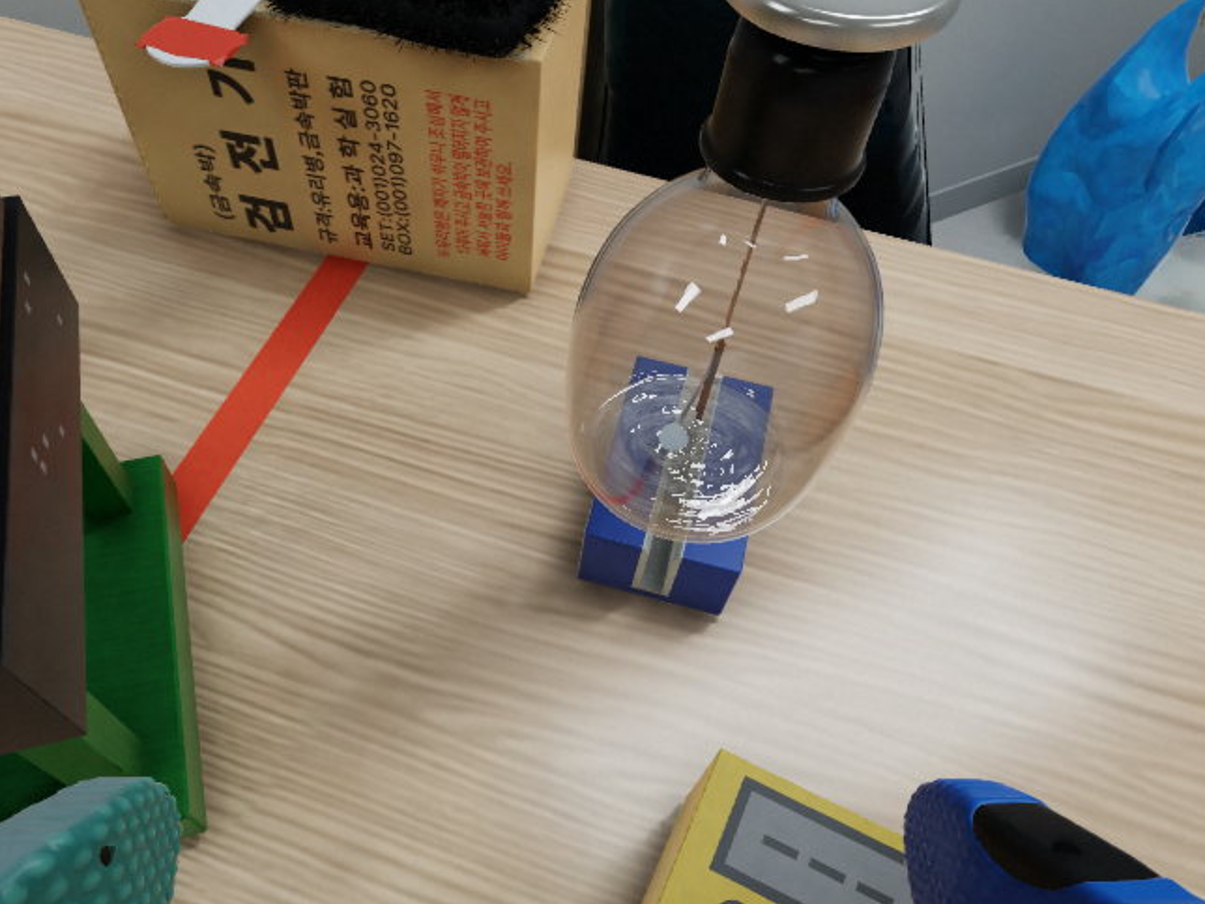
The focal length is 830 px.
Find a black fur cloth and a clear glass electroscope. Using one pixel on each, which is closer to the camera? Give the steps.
Black fur cloth: at (470, 14), depth ≈ 27.1 cm
Clear glass electroscope: at (768, 362), depth ≈ 19.9 cm
Compare the depths: 19.9 < 27.1
Closer to the camera: clear glass electroscope
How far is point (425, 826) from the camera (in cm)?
24.8
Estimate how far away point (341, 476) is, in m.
0.312
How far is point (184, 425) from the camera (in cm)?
32.1
